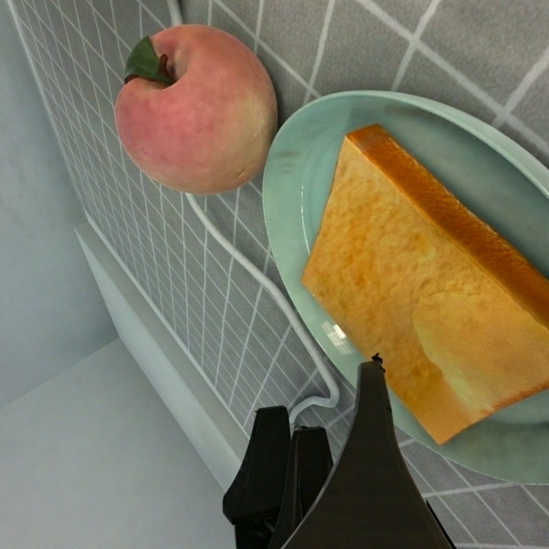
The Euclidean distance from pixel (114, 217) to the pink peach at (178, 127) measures 557 millimetres.
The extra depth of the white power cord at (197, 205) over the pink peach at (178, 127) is 152 millimetres.
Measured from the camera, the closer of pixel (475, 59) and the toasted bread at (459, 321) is pixel (475, 59).
